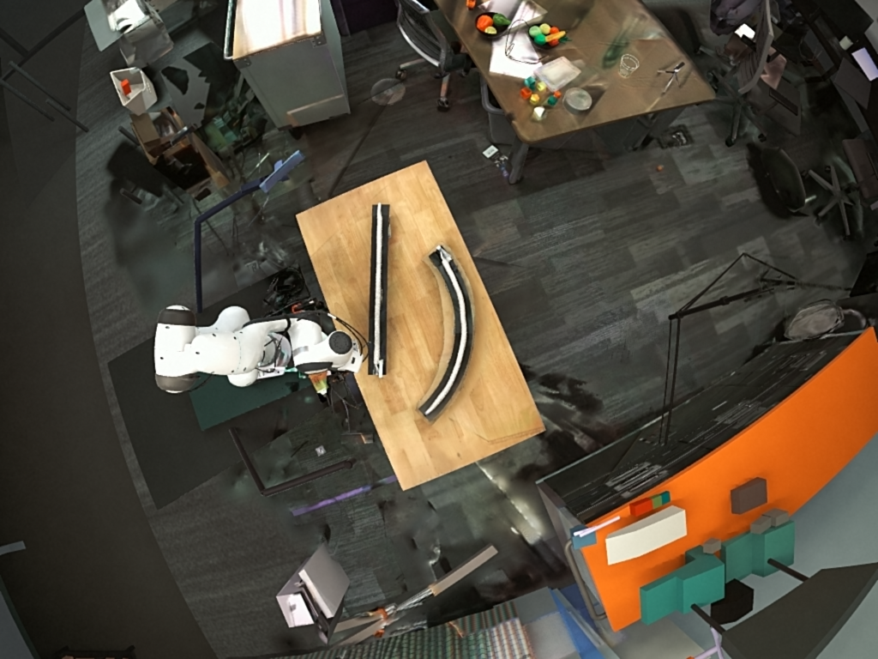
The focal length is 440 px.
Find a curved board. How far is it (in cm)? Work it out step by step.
Location: (442, 277)
Endpoints: (443, 413), (450, 248)
Apparent span = sqrt((450 - 443)^2 + (413 - 248)^2) = 165 px
Real span: about 62.3 cm
Distance from the camera = focal length * real span / apparent span = 440 * 62.3 / 165 = 166.1 cm
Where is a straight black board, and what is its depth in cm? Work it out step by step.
Location: (383, 317)
Endpoints: (384, 374), (386, 204)
Apparent span = sqrt((386 - 384)^2 + (374 - 204)^2) = 170 px
Real span: about 66.5 cm
Distance from the camera = focal length * real span / apparent span = 440 * 66.5 / 170 = 172.1 cm
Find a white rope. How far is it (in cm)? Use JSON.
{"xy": [380, 219], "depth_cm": 166.6}
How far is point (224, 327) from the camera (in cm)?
121.0
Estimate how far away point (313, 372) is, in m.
1.25
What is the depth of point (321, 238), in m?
1.74
